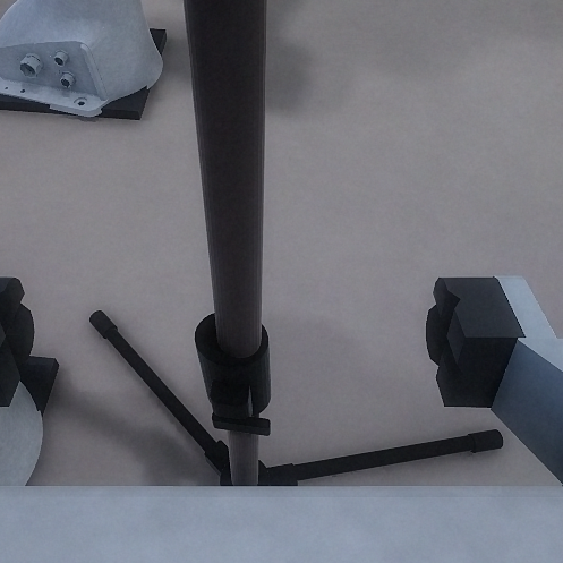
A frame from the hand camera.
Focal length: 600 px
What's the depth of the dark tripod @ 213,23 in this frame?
Depth: 13.1 centimetres.
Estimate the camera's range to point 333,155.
It's about 70.3 centimetres away.
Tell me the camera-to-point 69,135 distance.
About 70.8 centimetres.
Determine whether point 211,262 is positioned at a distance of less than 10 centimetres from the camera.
no
